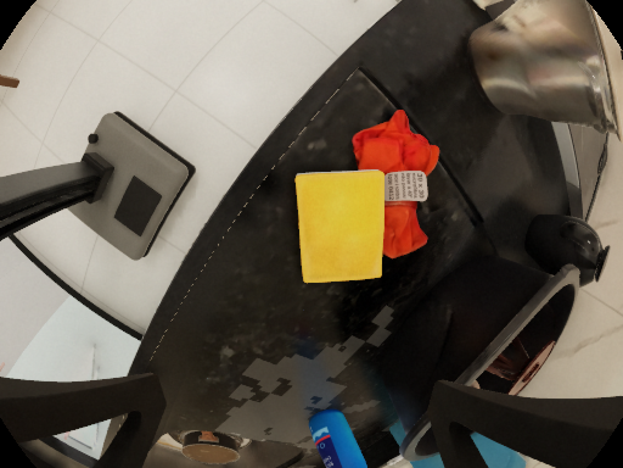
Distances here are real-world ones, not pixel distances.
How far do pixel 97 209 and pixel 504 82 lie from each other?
1229mm

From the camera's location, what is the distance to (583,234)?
21.9cm

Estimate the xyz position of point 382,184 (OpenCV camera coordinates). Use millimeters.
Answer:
(62, -43, 209)

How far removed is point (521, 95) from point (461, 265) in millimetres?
239

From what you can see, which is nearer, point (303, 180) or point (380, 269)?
point (303, 180)

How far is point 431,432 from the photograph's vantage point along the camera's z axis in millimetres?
319

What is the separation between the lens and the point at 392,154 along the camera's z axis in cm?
21.7

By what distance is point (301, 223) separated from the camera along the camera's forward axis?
0.721 feet

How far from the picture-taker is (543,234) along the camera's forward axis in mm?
301

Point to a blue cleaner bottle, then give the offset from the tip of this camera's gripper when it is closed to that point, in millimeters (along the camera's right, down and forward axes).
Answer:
(330,429), offset (37, 265, 254)

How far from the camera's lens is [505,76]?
168 millimetres

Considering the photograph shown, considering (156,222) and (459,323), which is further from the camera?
(156,222)

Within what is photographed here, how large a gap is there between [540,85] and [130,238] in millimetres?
1192

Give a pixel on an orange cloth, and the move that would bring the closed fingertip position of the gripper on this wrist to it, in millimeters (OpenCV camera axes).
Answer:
(413, 159), offset (102, -124, 152)

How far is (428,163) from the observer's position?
22.0cm

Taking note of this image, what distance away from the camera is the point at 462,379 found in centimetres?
17.6

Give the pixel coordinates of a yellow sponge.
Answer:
[335,245]

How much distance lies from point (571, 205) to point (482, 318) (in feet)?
1.487

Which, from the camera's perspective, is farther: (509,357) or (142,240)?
(142,240)

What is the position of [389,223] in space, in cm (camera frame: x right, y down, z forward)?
(8.0, -1.0, 24.4)
